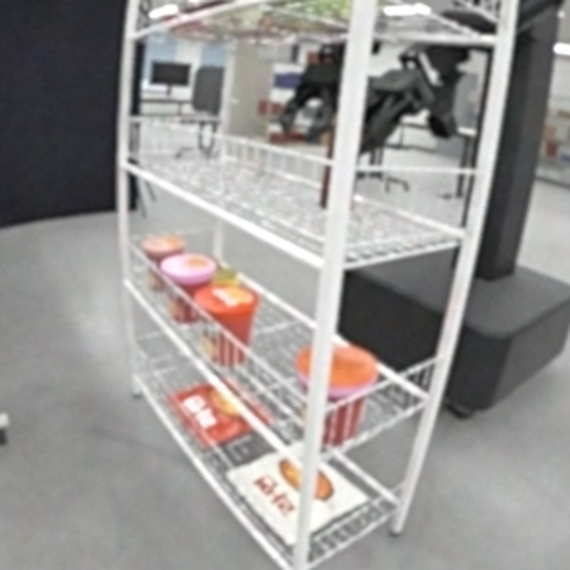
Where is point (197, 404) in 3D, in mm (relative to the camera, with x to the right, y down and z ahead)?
(-198, 262, 1002)

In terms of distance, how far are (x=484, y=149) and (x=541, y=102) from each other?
2.761 feet

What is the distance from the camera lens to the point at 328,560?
2.439ft

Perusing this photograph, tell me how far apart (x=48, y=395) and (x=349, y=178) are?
1.065 meters

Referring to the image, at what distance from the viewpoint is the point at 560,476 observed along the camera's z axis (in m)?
0.929

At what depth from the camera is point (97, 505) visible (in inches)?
31.94

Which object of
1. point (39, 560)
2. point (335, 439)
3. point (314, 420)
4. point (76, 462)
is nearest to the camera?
point (314, 420)

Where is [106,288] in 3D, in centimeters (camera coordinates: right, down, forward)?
(-71.4, 1.4, 177.0)

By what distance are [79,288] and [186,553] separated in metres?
1.278

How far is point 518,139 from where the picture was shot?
43.68 inches

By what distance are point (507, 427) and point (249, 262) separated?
1.396 m

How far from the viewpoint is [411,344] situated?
1.165m

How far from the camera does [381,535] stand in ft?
2.619

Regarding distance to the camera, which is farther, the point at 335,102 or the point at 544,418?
the point at 544,418

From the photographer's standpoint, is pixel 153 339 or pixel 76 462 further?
pixel 153 339

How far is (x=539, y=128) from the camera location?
1.160m

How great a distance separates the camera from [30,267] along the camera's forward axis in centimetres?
189.9
